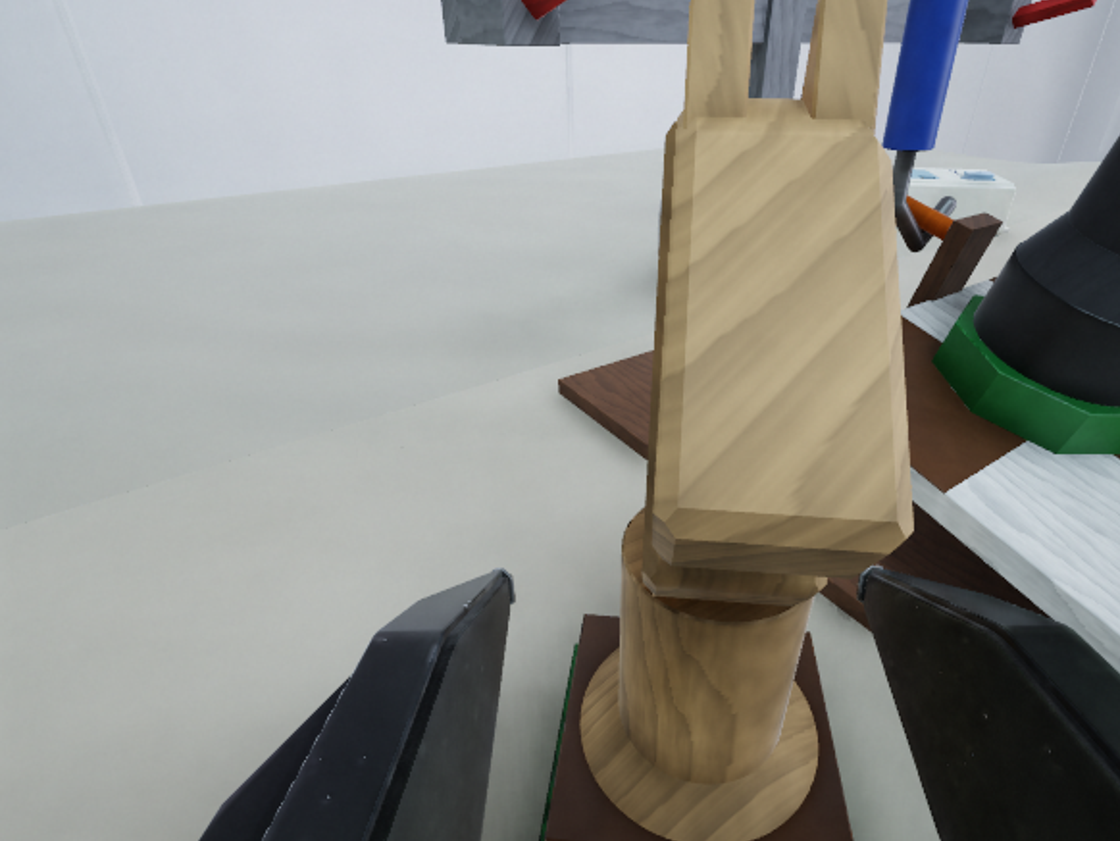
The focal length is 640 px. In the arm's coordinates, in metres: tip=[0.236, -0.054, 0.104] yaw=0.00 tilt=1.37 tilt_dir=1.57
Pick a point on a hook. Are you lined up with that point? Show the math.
Hook: at (945, 10)
Going straight down, the gripper lands at: (689, 679)
Offset right in the picture ~ 0.065 m
Offset up in the picture ~ 0.114 m
Picture right, in the arm's axes = (cos(yaw), sin(yaw)) = (cos(0.00), sin(0.00)) = (1.000, 0.000)
Picture up, in the arm's axes = (-sin(yaw), cos(yaw)) = (0.000, 1.000)
Move = offset right * picture right + offset up * picture up = 0.065 * (1.000, 0.000) + 0.114 * (0.000, 1.000) = (0.065, 0.114) m
Goal = tip + move = (0.236, -0.054) + (0.065, 0.114) = (0.301, 0.060) m
Distance to move = sqrt(0.065**2 + 0.114**2) = 0.131 m
Lined up (within 0.02 m)? 0.131 >= 0.02, so no
